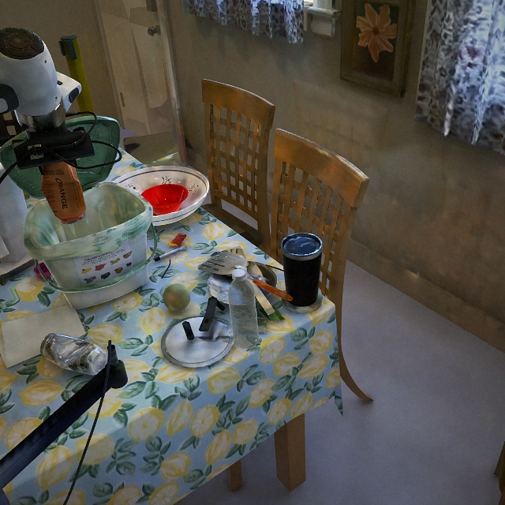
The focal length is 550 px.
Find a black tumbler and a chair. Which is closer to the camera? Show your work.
Black tumbler: at (298, 279), depth ~ 122.9 cm
Chair: at (233, 94), depth ~ 205.5 cm
Depths: 122.9 < 205.5
Closer: black tumbler
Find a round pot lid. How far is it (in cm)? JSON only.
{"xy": [203, 339], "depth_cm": 121.0}
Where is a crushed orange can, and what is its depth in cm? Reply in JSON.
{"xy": [57, 191], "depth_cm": 117.3}
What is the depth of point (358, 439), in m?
1.868
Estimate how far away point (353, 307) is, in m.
2.429
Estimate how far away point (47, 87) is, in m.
0.910
